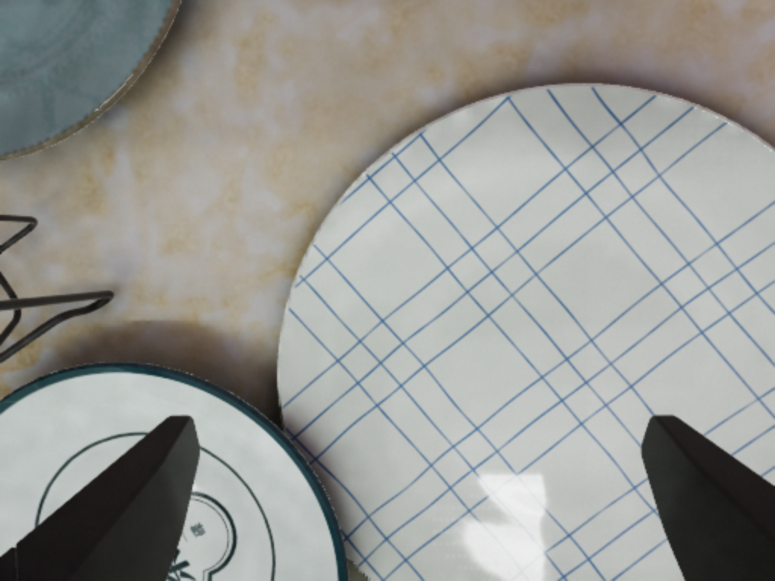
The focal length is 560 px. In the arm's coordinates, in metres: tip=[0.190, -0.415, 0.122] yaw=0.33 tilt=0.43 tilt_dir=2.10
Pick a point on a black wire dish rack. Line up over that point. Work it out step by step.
Black wire dish rack: at (37, 300)
Going straight down, the gripper lands at: (431, 318)
Gap right in the picture ≈ -0.147 m
Gap up in the picture ≈ 0.013 m
Picture right, in the arm's axes = (cos(yaw), sin(yaw)) = (cos(0.33), sin(0.33)) = (0.946, 0.324)
Picture up, in the arm's axes = (-sin(yaw), cos(yaw)) = (-0.324, 0.946)
Move = gap right * picture right + gap up * picture up = -0.147 * (0.946, 0.324) + 0.013 * (-0.324, 0.946) = (-0.143, -0.035) m
Target = tip + move = (0.190, -0.415) + (-0.143, -0.035) = (0.047, -0.450) m
Distance to move = sqrt((-0.143)^2 + (-0.035)^2) = 0.147 m
Already lined up (within 0.02 m)? 0.147 >= 0.02, so no
